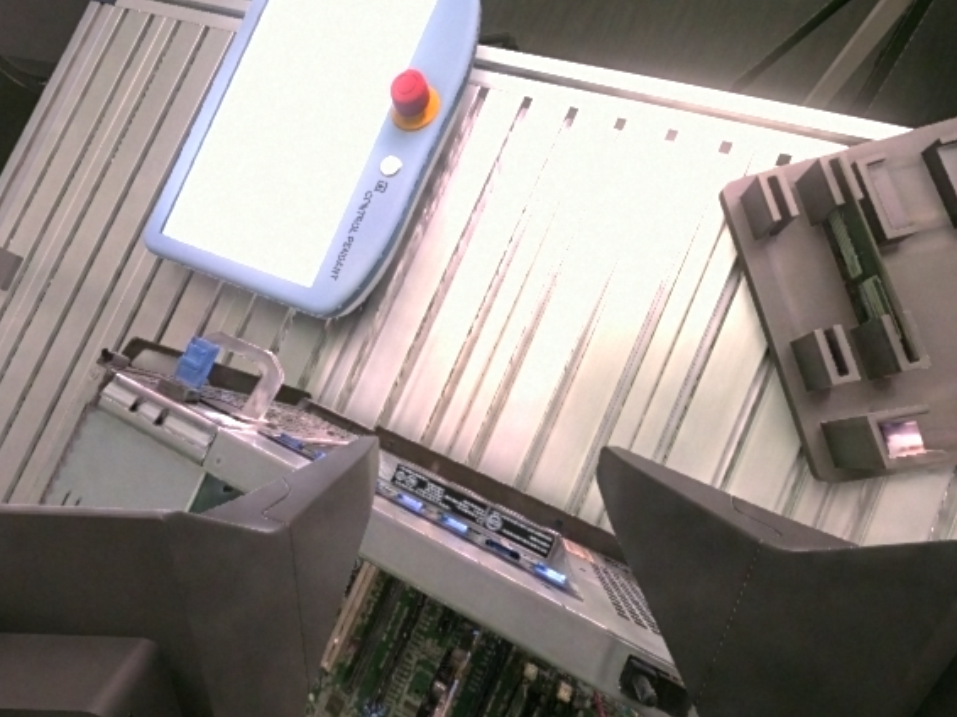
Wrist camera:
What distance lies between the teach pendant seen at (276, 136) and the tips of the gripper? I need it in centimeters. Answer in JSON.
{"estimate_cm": 36.6}

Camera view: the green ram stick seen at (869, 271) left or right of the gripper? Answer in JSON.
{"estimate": "right"}

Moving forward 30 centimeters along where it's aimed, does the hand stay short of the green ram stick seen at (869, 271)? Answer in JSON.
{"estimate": false}

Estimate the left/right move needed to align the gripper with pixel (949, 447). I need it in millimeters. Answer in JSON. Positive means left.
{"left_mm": -293}

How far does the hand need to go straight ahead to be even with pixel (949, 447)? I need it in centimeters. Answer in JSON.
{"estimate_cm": 12.3}

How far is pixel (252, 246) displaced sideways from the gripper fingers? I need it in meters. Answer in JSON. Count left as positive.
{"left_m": 0.171}

